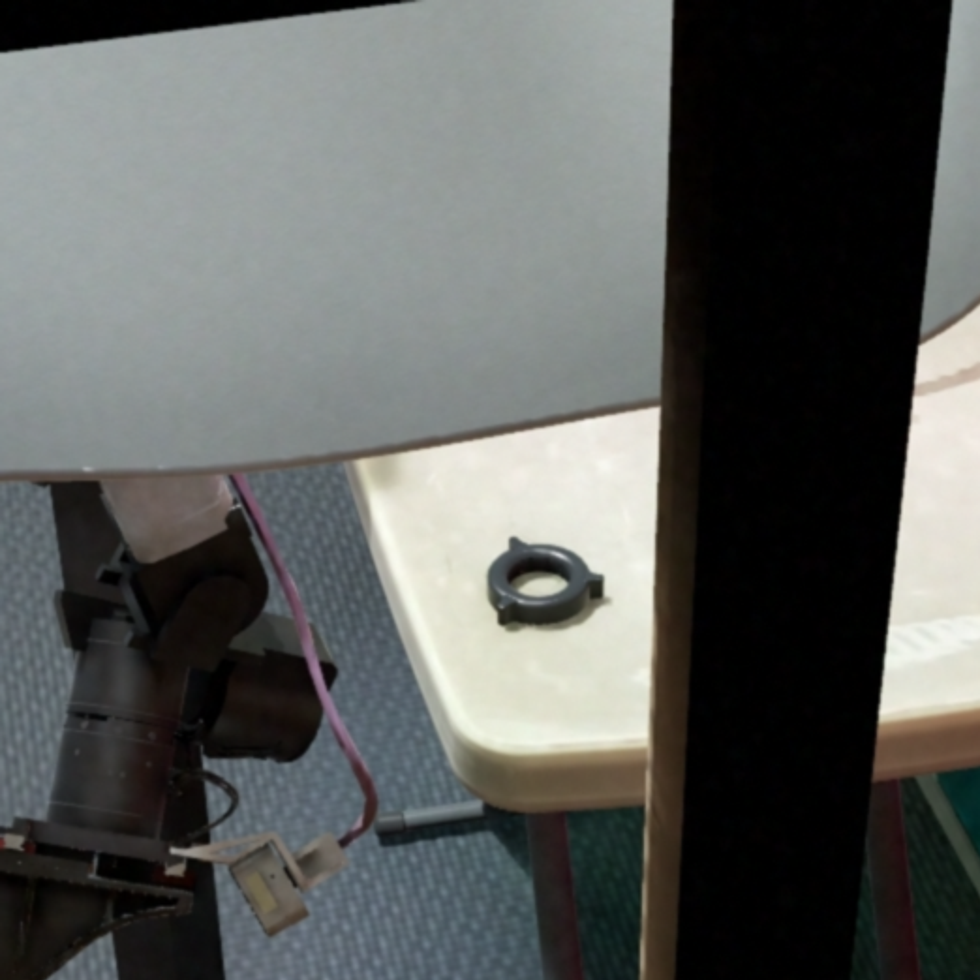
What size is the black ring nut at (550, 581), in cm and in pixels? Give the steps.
Physical size ≈ 6.1 cm
Edge pixels: (486, 581), (604, 581)
Apparent size = 604 - 486 = 118 px
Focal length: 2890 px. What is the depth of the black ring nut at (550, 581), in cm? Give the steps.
Distance from the camera = focal length · physical size / apparent size = 2890 · 6.1 / 118 = 149.4 cm
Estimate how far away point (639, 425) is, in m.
1.628
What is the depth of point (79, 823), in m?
1.418
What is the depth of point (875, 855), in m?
1.997
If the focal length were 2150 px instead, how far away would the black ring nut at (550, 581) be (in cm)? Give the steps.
Distance from the camera = focal length · physical size / apparent size = 2150 · 6.1 / 118 = 111.1 cm
